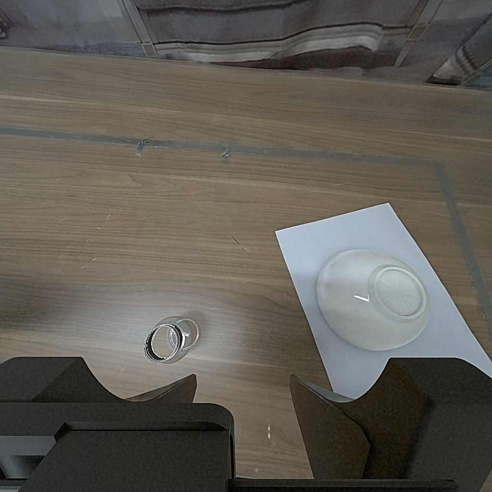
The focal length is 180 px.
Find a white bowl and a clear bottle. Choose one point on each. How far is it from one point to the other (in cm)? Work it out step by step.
White bowl: pixel (385, 295), depth ~ 20.7 cm
Clear bottle: pixel (179, 346), depth ~ 18.1 cm
Gap in the image plane ~ 23.1 cm
Depth gap = 20.7 - 18.1 = 2.6 cm
Straight-line distance = sqrt(gap in the image plane**2 + depth gap**2) = sqrt(23.1**2 + 2.6**2) = 23.2 cm
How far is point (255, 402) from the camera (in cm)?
22.2
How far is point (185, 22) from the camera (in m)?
0.392
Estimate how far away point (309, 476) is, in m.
0.201
